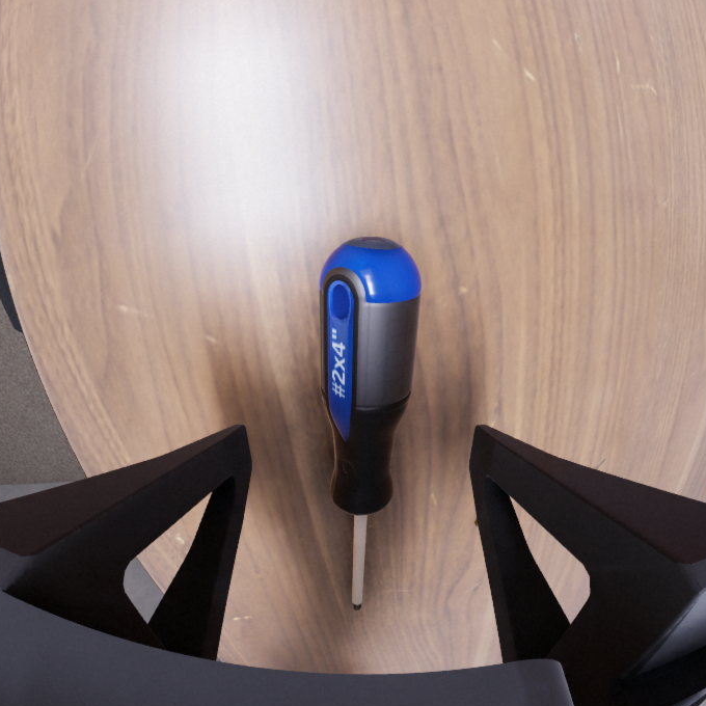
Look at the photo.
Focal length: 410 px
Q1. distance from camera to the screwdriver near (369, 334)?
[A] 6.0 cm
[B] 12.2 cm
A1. [B]

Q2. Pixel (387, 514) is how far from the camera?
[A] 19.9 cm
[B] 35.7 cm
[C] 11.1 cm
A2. [A]

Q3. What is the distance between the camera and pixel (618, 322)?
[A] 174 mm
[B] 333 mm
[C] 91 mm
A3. [A]

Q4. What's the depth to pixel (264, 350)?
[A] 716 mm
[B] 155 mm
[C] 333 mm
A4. [B]

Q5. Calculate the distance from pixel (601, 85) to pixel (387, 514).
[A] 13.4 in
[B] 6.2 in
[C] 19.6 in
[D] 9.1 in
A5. [D]

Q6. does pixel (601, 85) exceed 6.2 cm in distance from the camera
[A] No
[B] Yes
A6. [B]

